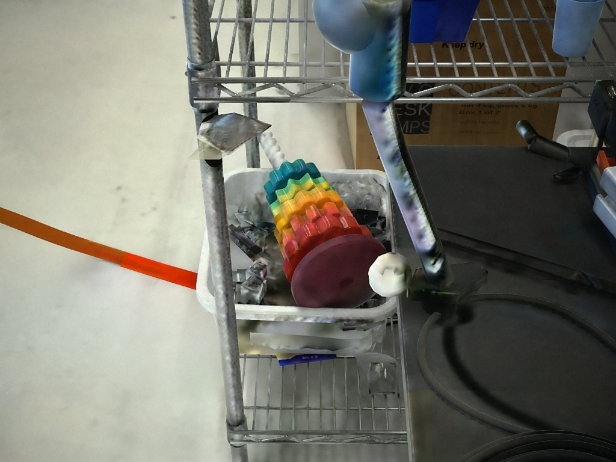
Now determine: the light blue cup @ (x=575, y=36) or the point at (x=127, y=253), which is farther from the camera? Tell me briefly.
The point at (x=127, y=253), it's more distant.
Now determine: the point at (x=516, y=46) or the point at (x=501, y=243), which is farther from the camera? Tell me briefly.
The point at (x=516, y=46), it's more distant.
Now determine: the point at (x=426, y=92) or the point at (x=308, y=215), which is farther from the camera? Tell me briefly.
The point at (x=308, y=215), it's more distant.
Now determine: the point at (x=253, y=343) or the point at (x=536, y=416), which is farther from the camera? Tell me briefly.
The point at (x=253, y=343), it's more distant.
Length of the straight line joining the point at (x=516, y=46) and the point at (x=127, y=253)? Tell me briefly.
Estimated: 908 mm.
Based on this photo, what's the distance between the point at (x=253, y=343) and the point at (x=308, y=215)? Tell me briefly.
The distance is about 225 mm.
